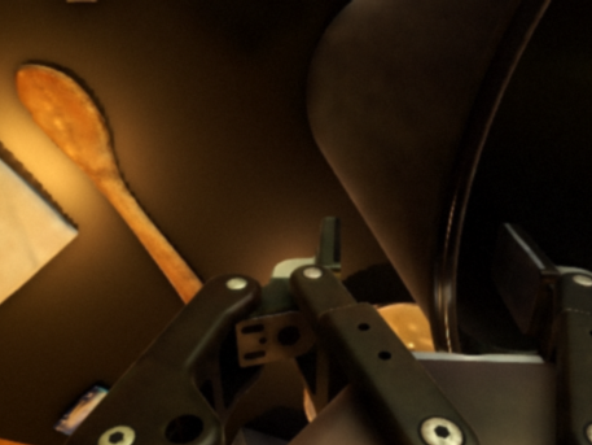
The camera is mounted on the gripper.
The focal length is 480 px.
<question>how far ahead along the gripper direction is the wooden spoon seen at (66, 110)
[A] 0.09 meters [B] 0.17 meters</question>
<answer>[B] 0.17 meters</answer>
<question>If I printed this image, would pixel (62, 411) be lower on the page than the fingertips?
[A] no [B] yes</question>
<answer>[B] yes</answer>
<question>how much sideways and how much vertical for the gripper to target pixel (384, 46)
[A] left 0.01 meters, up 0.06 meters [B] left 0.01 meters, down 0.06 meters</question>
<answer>[A] left 0.01 meters, up 0.06 meters</answer>
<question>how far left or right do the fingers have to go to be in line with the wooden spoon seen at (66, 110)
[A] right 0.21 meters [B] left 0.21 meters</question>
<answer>[B] left 0.21 meters</answer>
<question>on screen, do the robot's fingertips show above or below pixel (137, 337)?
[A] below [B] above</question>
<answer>[B] above</answer>
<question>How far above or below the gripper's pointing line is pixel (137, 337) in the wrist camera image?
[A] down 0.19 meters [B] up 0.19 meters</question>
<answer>[A] down 0.19 meters</answer>
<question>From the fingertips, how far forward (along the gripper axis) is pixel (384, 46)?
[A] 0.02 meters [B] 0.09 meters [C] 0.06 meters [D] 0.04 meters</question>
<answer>[B] 0.09 meters</answer>
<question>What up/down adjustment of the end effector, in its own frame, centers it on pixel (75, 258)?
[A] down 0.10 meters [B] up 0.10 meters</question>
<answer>[A] down 0.10 meters</answer>
